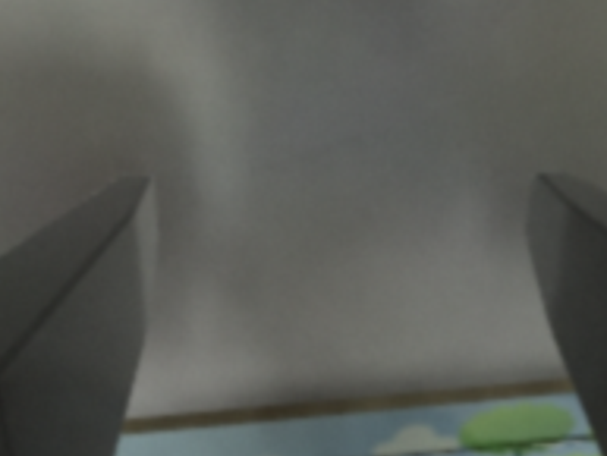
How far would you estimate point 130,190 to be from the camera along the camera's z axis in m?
0.10

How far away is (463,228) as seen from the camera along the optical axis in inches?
5.88

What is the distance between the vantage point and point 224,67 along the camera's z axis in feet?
0.43

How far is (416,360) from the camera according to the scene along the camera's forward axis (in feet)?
0.53

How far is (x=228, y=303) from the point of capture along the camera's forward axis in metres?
0.15

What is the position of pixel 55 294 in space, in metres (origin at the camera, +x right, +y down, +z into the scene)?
(-0.022, 0.006, 0.076)

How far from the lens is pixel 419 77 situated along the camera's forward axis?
0.447ft

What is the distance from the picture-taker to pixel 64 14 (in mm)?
125

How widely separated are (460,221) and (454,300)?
16 mm

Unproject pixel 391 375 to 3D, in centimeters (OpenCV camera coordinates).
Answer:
(1.7, 2.8, 16.1)

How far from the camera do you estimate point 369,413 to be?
15.8cm

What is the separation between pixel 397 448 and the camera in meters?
0.16

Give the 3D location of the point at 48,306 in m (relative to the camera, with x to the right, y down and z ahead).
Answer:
(-0.022, 0.007, 0.074)
